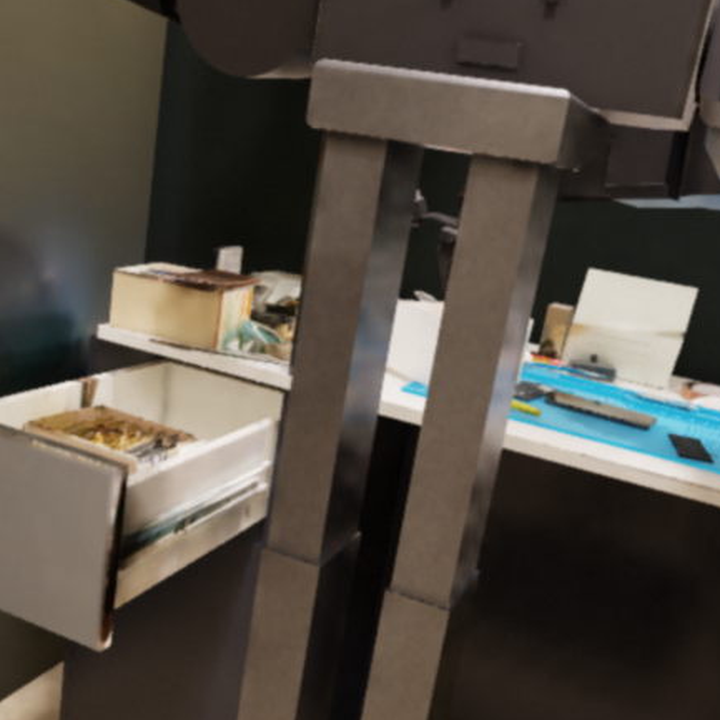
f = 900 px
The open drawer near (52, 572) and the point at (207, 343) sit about 40.0 cm from each other.
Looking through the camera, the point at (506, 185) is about 53.2 cm away.
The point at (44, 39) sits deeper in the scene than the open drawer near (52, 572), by 66.0 cm.
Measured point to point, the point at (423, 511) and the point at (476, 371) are 9.9 cm apart.
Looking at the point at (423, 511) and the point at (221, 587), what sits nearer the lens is the point at (423, 511).
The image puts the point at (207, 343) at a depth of 119.5 cm.
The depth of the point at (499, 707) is 164.9 cm.
